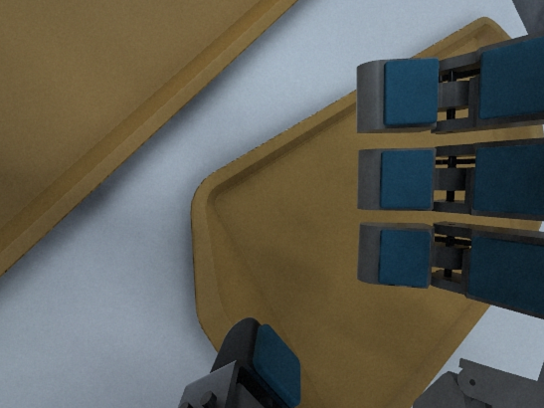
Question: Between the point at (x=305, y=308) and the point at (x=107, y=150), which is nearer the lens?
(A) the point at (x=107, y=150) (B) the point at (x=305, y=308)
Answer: A

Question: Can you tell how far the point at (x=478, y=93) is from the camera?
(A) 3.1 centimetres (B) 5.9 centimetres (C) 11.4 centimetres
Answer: C

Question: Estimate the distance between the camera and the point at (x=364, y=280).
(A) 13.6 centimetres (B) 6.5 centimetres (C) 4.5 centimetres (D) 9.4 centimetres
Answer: A

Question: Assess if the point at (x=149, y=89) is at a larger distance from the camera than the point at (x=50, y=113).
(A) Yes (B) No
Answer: A

